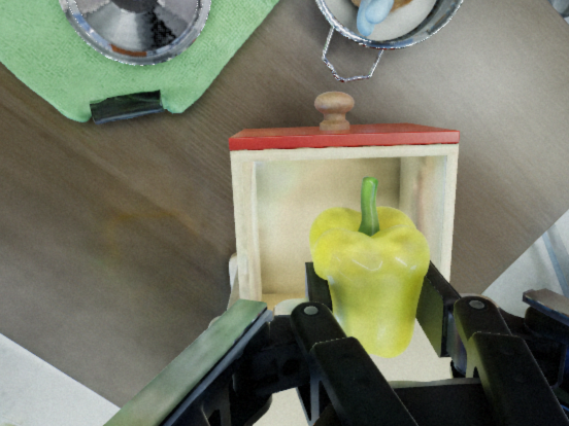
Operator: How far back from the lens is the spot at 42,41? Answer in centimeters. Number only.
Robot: 27.9
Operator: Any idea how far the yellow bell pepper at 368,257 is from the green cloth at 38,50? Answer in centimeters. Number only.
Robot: 26.5
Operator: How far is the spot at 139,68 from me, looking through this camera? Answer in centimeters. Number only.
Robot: 28.3
